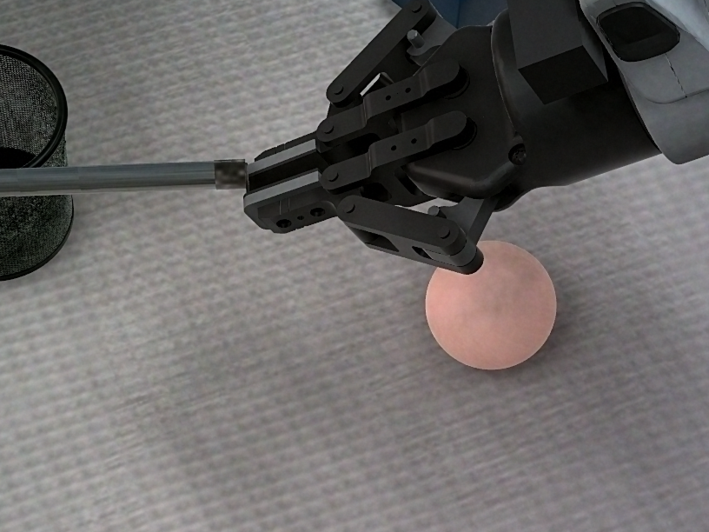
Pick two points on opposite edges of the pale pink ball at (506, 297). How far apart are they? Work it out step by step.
Physical size ≈ 6.1 cm
Endpoints: (437, 341), (547, 272)
Apparent size = sqrt((547 - 437)^2 + (341 - 272)^2) = 130 px
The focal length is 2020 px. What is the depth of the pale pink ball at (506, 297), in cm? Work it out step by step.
Distance = focal length * physical size / apparent size = 2020 * 6.1 / 130 = 94.8 cm
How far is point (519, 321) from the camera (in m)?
0.940
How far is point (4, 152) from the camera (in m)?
1.047
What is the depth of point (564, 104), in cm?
77.0
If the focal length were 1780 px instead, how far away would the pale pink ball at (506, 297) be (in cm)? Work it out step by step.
Distance = focal length * physical size / apparent size = 1780 * 6.1 / 130 = 83.5 cm
